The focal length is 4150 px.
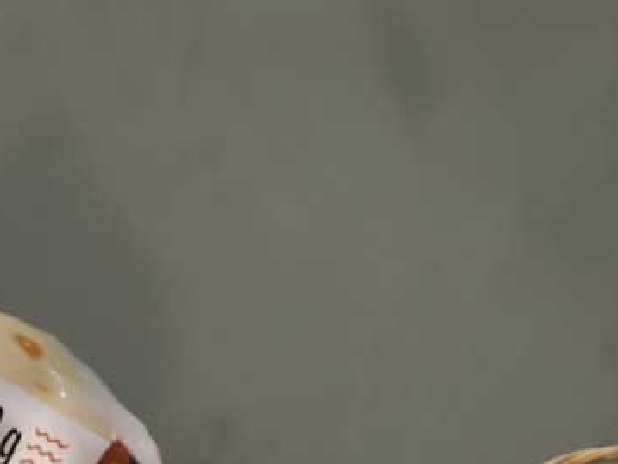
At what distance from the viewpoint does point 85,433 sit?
161.1 cm

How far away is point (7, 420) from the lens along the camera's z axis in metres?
1.619

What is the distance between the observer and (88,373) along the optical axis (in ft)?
5.336

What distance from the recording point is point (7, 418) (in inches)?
63.77
